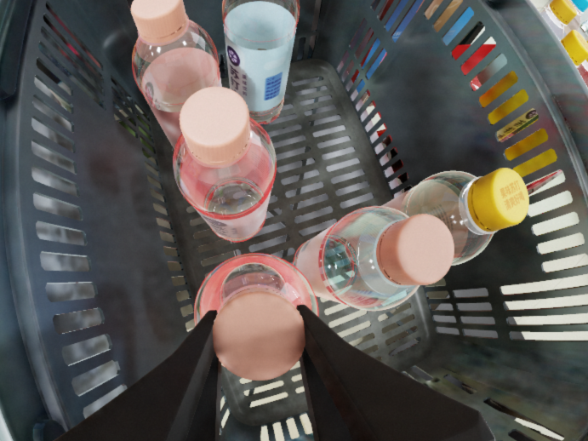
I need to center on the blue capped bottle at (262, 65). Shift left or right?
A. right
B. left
A
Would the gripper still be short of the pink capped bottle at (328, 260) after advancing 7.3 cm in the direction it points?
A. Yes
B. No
B
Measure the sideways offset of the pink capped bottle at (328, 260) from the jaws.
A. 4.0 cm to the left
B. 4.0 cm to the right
B
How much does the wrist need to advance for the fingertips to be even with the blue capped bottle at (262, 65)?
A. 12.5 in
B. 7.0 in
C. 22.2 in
B
